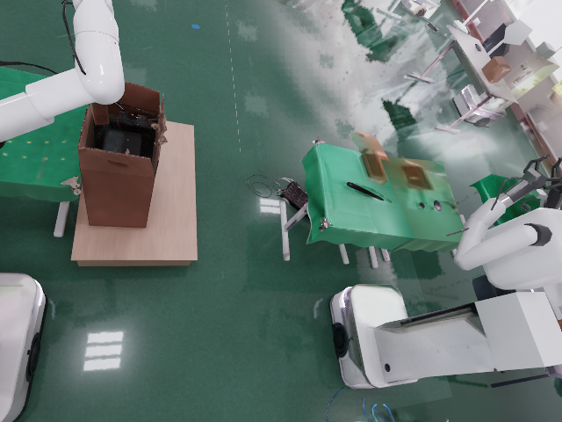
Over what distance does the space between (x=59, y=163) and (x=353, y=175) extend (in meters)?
1.626

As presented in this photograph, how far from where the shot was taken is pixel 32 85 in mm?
751

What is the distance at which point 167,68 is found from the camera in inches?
114.22

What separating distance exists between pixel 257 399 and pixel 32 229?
1686mm

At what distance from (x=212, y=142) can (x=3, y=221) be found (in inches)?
58.01

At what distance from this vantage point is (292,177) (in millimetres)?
2936

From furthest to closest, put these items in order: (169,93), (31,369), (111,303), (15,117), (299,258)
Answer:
(169,93), (299,258), (111,303), (31,369), (15,117)

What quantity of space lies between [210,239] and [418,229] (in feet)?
4.722

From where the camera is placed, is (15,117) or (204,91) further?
(204,91)

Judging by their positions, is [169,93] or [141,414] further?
[169,93]

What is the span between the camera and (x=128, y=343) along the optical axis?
6.114 ft

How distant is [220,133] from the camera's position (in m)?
2.821

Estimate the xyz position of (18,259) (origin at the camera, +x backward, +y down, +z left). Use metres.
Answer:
(-1.827, 0.272, 1.465)

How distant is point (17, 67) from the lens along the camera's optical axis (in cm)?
232.8

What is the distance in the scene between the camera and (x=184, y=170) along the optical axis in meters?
2.284

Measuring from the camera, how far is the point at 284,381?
6.956ft

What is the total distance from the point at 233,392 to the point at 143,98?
1.731 meters

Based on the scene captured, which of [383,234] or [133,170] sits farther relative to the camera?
[383,234]

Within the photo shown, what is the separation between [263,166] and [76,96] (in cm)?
211.6

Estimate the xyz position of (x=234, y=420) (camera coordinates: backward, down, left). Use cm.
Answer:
(-190.9, 122.3, 26.9)

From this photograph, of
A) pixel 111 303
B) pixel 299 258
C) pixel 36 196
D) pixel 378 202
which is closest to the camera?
pixel 36 196

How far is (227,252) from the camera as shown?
2357 millimetres

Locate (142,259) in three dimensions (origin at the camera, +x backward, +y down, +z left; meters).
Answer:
(-1.907, 0.284, 0.807)
